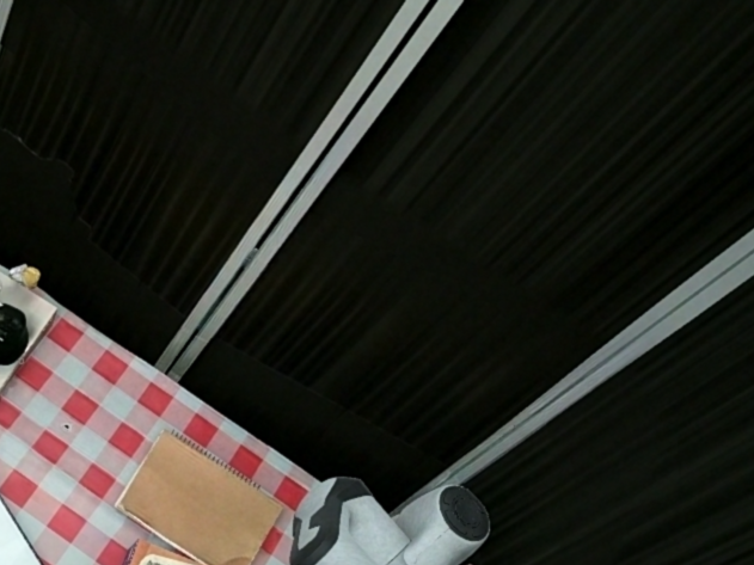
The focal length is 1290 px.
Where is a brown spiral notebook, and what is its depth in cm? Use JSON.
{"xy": [237, 517], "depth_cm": 185.0}
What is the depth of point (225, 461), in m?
1.899
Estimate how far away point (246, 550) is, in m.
1.832
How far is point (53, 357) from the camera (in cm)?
187.8
